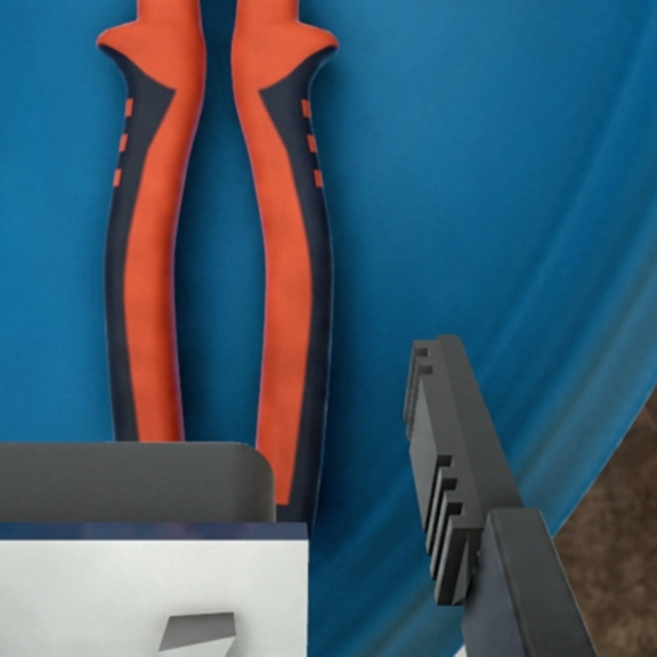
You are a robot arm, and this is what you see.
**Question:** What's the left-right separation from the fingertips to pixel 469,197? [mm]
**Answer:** 58mm right to line up with pixel 469,197.

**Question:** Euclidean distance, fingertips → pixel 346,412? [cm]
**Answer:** About 7.3cm from pixel 346,412.

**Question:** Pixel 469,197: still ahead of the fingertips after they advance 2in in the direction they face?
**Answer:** Yes

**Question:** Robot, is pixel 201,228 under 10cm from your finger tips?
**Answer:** Yes

